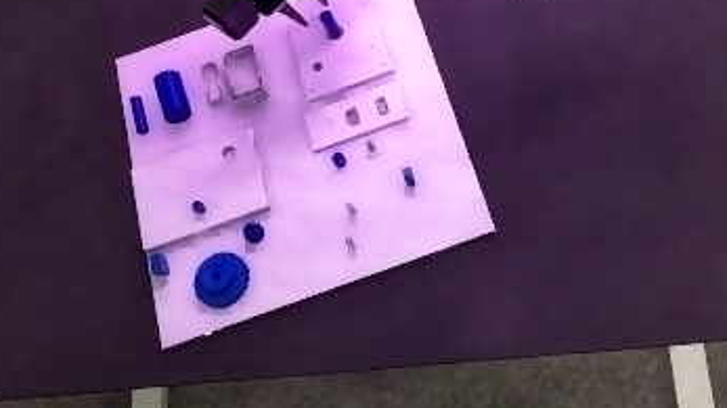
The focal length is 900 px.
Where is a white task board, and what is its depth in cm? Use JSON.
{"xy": [239, 93], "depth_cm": 109.4}
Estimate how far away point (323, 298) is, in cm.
98.0
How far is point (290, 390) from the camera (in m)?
1.795
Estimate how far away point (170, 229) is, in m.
1.024
